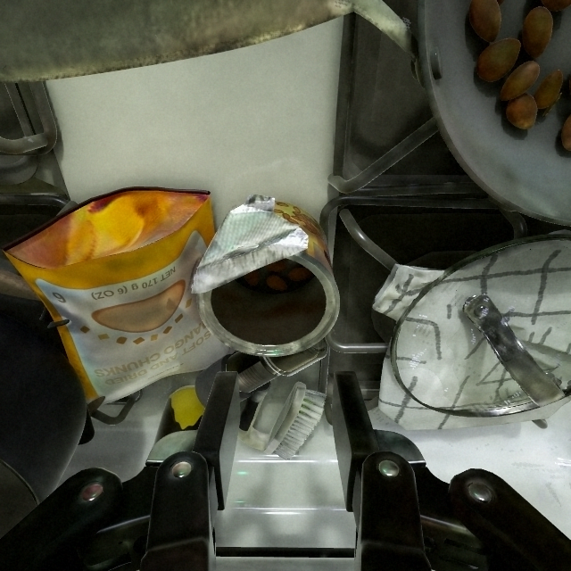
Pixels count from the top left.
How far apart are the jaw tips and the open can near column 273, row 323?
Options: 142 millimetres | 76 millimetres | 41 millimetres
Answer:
142 millimetres
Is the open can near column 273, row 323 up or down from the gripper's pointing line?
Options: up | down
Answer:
down
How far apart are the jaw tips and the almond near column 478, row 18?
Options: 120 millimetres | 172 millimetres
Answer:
172 millimetres
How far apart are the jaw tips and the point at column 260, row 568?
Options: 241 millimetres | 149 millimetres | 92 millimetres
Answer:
241 millimetres
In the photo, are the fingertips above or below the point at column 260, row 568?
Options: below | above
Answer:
above
